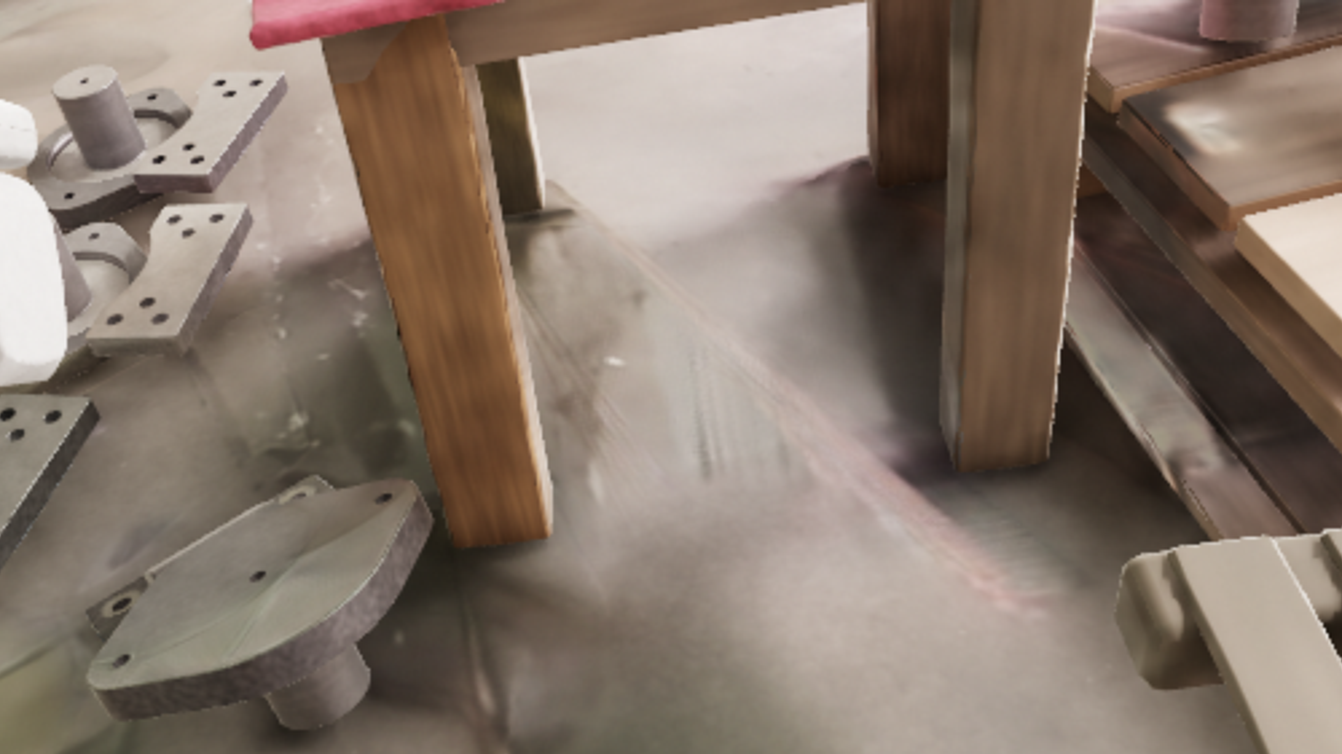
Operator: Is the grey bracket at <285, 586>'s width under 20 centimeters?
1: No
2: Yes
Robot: 2: Yes
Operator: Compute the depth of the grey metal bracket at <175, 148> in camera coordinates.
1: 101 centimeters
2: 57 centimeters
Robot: 1: 101 centimeters
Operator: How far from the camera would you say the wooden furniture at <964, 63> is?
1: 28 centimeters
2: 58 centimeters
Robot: 2: 58 centimeters
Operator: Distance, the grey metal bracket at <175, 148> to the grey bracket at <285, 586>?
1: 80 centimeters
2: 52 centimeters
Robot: 2: 52 centimeters
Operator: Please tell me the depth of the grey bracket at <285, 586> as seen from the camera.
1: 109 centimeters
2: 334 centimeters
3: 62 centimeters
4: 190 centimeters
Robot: 3: 62 centimeters
